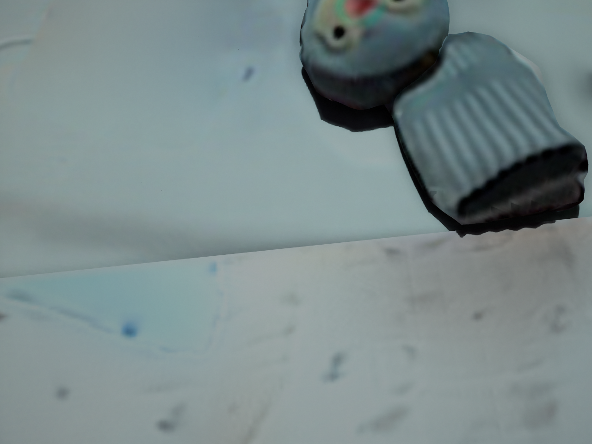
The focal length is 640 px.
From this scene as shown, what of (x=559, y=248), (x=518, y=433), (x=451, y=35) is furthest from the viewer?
(x=451, y=35)

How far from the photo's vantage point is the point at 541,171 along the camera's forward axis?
17.9 cm

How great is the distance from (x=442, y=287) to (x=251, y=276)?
5.5 cm

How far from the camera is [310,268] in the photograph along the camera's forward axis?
187mm

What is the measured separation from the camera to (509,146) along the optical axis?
18.3 cm

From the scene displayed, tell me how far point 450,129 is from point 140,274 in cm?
10.1

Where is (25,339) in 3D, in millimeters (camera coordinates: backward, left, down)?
(-180, 76, 33)

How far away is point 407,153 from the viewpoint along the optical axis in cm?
19.9

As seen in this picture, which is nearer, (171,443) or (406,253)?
(171,443)

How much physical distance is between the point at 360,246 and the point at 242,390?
5.4cm

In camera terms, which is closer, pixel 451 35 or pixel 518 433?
pixel 518 433

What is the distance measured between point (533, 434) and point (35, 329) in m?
0.138

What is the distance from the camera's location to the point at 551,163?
0.179m

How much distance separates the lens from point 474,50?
203mm

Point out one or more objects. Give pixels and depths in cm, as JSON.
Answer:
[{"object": "baby sock", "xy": [494, 115], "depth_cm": 19.0}]

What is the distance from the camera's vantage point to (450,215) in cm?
18.9

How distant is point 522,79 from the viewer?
19.6 centimetres

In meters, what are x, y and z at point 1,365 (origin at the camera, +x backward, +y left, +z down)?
(-0.177, 0.081, 0.040)
